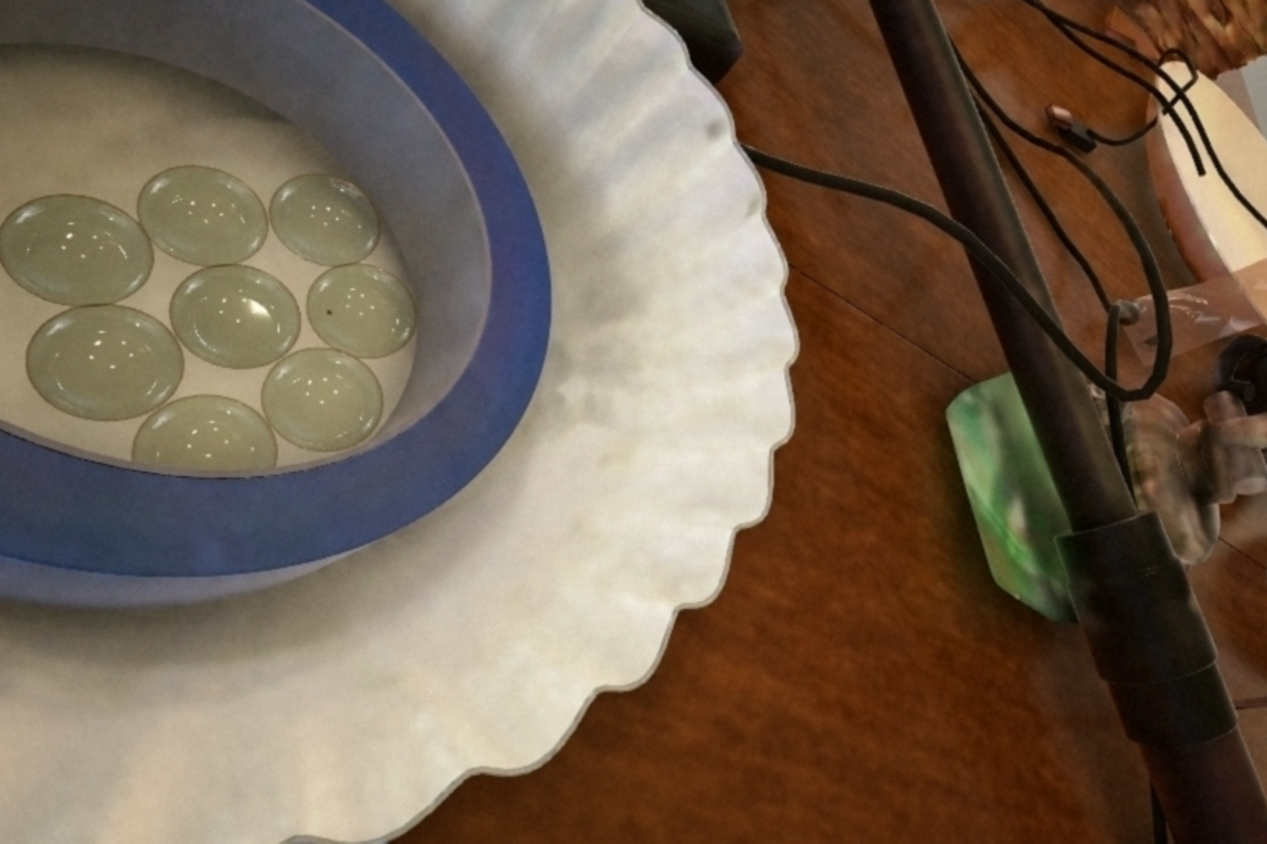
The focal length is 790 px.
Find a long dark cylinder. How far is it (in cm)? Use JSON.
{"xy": [1182, 711], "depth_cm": 19.9}
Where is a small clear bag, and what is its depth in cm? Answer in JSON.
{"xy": [1232, 309], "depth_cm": 32.9}
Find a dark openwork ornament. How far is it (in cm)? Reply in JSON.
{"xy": [1208, 455], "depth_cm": 26.8}
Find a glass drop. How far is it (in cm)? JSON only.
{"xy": [113, 255], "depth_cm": 12.3}
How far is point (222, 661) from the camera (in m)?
0.113
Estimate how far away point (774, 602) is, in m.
0.184
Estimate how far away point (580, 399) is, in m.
0.168
